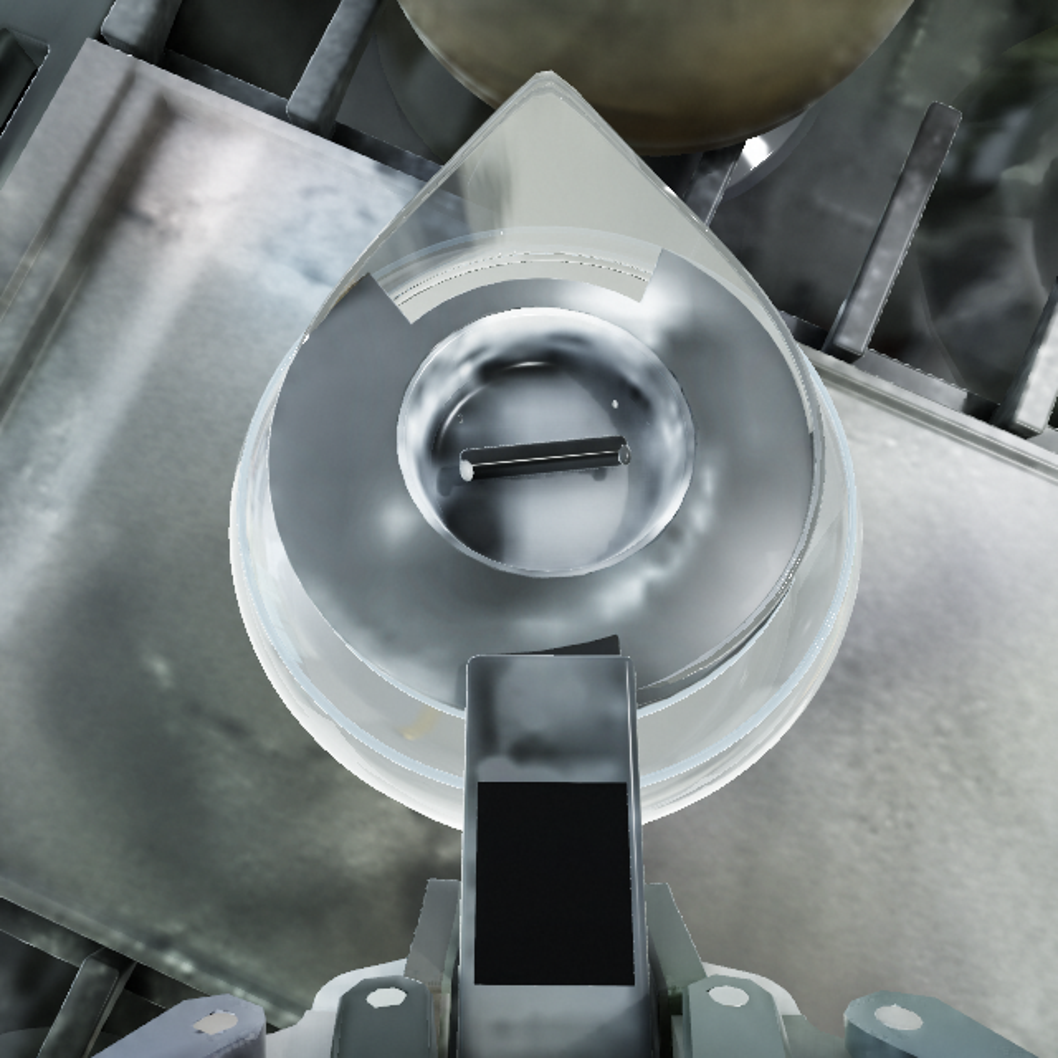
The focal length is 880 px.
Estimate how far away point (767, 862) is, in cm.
24.1
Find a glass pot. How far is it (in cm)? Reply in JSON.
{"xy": [538, 339], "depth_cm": 16.2}
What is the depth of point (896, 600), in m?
0.251
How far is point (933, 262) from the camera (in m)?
0.331
